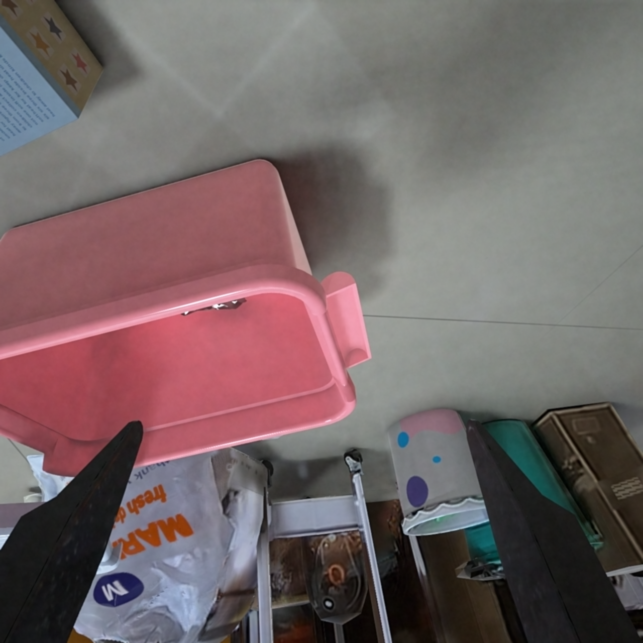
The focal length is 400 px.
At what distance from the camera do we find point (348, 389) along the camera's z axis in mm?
316

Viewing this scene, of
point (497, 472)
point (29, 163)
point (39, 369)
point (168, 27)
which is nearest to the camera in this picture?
point (497, 472)

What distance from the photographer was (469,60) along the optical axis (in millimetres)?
279

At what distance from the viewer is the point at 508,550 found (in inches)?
3.76

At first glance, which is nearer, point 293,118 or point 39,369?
point 293,118

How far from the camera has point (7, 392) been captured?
1.000ft

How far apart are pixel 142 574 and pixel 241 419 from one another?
392 millimetres

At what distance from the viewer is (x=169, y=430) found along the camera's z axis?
361 millimetres

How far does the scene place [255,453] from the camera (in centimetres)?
79.7

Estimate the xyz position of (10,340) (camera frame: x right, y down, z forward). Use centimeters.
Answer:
(-16.5, 1.0, 21.0)

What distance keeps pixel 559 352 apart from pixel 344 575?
0.543 m

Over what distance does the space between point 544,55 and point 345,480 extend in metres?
0.968

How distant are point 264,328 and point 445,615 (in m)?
0.891

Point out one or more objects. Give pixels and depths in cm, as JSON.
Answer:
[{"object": "white trolley", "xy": [333, 571], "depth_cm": 72.3}]

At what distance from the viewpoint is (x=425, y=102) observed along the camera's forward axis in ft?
0.977

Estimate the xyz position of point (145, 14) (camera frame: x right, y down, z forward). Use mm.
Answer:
(-104, -182, 234)

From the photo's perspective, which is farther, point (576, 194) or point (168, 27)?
point (576, 194)

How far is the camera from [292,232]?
0.294 meters
